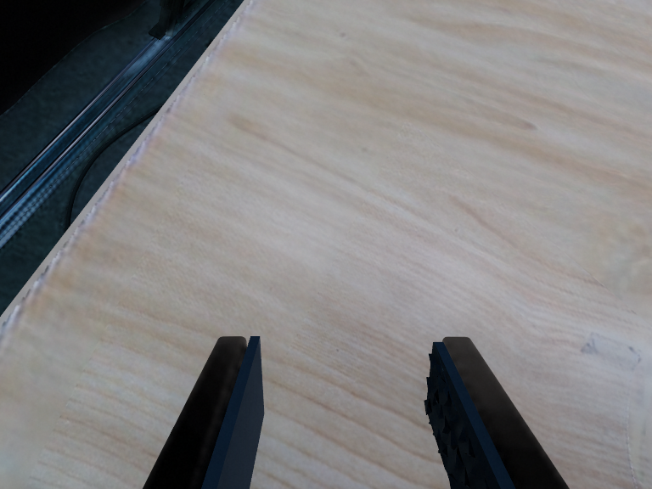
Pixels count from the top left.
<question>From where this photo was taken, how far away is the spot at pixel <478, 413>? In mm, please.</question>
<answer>68</answer>
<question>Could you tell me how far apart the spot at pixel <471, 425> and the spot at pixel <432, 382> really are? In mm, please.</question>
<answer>23</answer>
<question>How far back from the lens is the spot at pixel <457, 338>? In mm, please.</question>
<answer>89</answer>
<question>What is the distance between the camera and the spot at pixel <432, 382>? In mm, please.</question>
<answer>89</answer>
